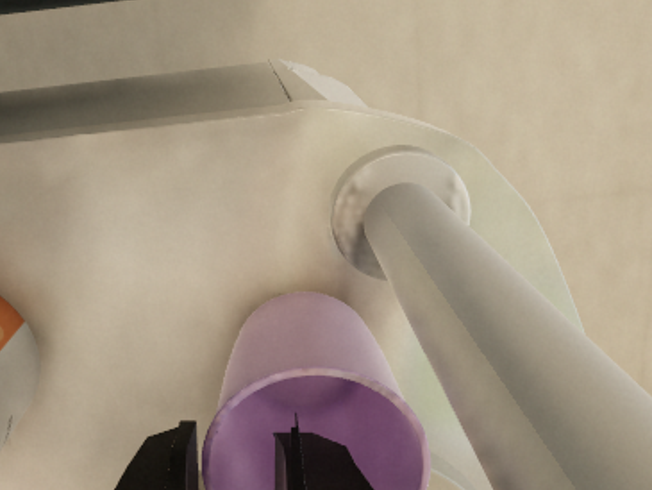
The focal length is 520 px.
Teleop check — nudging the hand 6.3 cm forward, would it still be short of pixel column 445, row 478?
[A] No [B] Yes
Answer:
A
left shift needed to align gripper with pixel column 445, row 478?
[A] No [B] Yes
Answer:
A
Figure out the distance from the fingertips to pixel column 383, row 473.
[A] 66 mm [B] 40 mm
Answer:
B
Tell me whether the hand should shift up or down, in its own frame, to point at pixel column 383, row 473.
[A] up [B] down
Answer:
B
